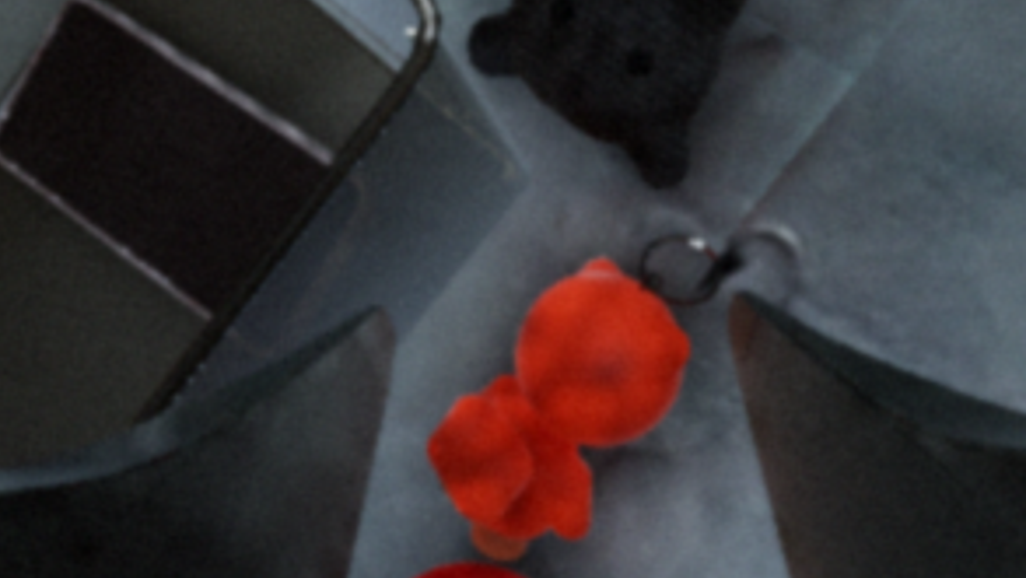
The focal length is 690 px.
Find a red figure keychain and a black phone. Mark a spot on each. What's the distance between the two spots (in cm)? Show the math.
Red figure keychain: at (579, 345), depth ≈ 17.7 cm
Black phone: at (96, 155), depth ≈ 23.8 cm
Difference in the image plane ≈ 17.6 cm
Depth difference = 23.8 − 17.7 = 6.1 cm
Straight-line distance = √(difference in the image plane² + depth difference²) = √(17.6² + 6.1²) = 18.6 cm
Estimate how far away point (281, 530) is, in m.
0.097
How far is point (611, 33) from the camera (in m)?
0.166
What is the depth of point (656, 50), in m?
0.168
